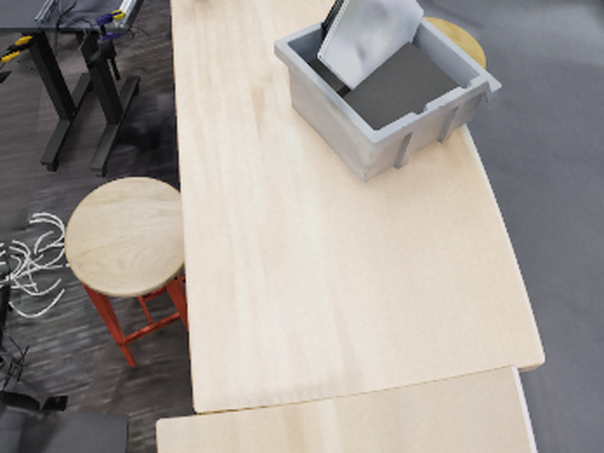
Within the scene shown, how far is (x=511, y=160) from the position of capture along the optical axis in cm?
240.1

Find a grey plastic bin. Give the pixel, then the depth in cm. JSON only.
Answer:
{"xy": [294, 52], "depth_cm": 99.4}

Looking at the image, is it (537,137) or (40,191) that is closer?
(40,191)

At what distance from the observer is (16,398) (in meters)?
1.62

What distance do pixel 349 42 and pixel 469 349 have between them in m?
0.57

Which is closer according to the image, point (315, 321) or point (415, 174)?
point (315, 321)

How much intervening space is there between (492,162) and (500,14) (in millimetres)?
1075

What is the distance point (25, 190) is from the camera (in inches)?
86.80

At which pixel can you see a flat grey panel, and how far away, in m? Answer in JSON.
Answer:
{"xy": [370, 37], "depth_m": 1.042}

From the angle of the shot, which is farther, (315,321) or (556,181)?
(556,181)

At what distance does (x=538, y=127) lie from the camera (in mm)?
2511

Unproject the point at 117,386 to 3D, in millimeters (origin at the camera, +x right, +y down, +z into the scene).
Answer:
(-625, 550, 1824)

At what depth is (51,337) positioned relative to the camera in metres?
1.89

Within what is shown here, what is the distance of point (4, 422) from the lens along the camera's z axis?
5.142 feet

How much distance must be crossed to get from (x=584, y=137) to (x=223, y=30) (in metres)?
1.97

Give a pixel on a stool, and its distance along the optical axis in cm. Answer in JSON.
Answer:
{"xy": [113, 229], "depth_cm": 133.5}

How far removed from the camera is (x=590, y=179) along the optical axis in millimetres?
2383

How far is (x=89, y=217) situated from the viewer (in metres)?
1.35

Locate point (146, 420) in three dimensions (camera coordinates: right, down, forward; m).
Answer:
(-0.507, 0.652, 1.772)

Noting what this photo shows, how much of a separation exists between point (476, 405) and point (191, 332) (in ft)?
1.57
